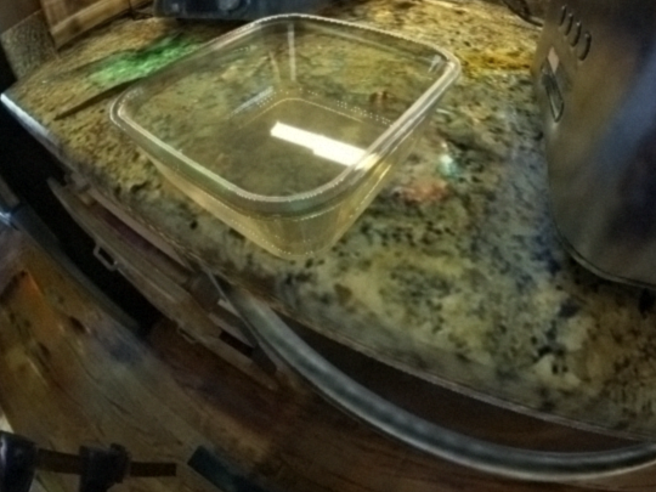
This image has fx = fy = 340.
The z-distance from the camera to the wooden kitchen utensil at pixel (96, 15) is 41.2 cm.
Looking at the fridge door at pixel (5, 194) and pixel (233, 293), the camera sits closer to pixel (233, 293).
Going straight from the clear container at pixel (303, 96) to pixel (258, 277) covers 15.0 cm.
